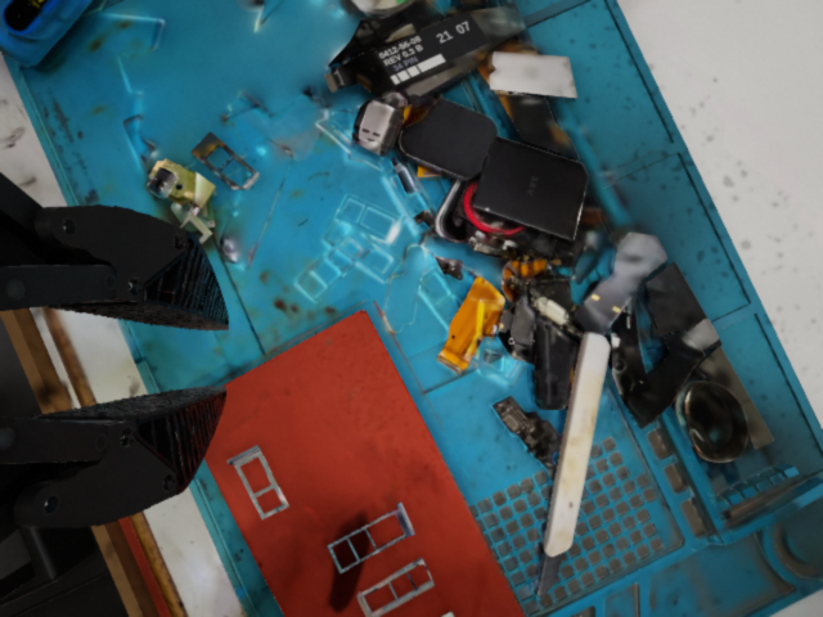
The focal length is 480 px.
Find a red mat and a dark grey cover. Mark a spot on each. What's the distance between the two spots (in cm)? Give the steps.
Red mat: at (341, 400), depth ~ 23.5 cm
Dark grey cover: at (450, 124), depth ~ 24.0 cm
Offset in the image plane ~ 14.8 cm
Depth offset = 24.0 - 23.5 = 0.5 cm
Total distance = sqrt(offset in the image plane**2 + depth offset**2) = sqrt(14.8**2 + 0.5**2) = 14.8 cm
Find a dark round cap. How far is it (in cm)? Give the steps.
Location: (702, 426)
Edges: (694, 381), (733, 459)
Size in the image = sqrt((733 - 694)**2 + (459 - 381)**2) = 87 px
Physical size ~ 4.2 cm
Depth = focal length * physical size / size in the image = 480 * 4.2 / 87 = 23.2 cm
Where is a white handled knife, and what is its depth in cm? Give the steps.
Location: (567, 518)
Edges: (547, 592), (597, 334)
Size in the image = sqrt((597 - 547)**2 + (592 - 334)**2) = 263 px
Physical size ~ 12.9 cm
Depth = focal length * physical size / size in the image = 480 * 12.9 / 263 = 23.5 cm
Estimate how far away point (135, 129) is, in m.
0.244
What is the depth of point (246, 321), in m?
0.241
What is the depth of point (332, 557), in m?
0.230
